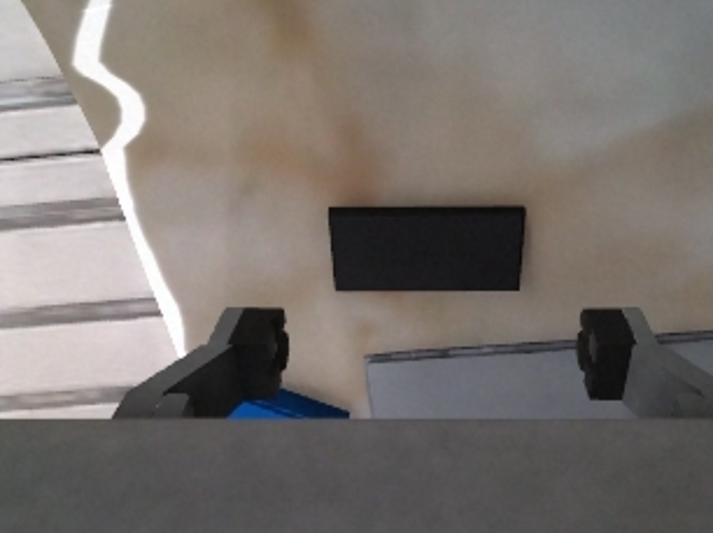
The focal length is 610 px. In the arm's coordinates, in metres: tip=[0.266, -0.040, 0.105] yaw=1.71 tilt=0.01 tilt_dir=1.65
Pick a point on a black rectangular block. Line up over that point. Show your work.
Black rectangular block: at (443, 254)
Spot straight below the gripper: (431, 245)
Offset right in the image ≈ 0.005 m
Offset up in the image ≈ -0.004 m
Image right, in the arm's axes = (cos(yaw), sin(yaw)) = (cos(1.71), sin(1.71)) = (-0.139, 0.990)
Image up, in the arm's axes = (-sin(yaw), cos(yaw)) = (-0.990, -0.139)
Move = offset right · image right + offset up · image up = 0.005 · (-0.139, 0.990) + (-0.004) · (-0.990, -0.139) = (0.003, 0.006) m
Goal = tip + move = (0.266, -0.040) + (0.003, 0.006) = (0.269, -0.034) m
Length of the move = √(0.003² + 0.006²) = 0.007 m
Lined up to begin with (within 0.02 m)? 0.007 < 0.02, so yes
